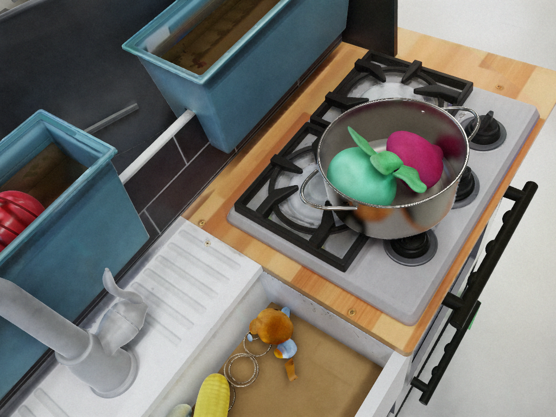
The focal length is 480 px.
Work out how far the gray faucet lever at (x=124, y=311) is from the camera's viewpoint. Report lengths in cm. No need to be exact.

41cm.

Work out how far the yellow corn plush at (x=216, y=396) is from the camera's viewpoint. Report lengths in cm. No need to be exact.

48cm.

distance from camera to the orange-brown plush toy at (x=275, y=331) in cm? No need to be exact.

51cm.

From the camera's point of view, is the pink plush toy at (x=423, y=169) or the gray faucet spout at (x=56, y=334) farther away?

The pink plush toy.

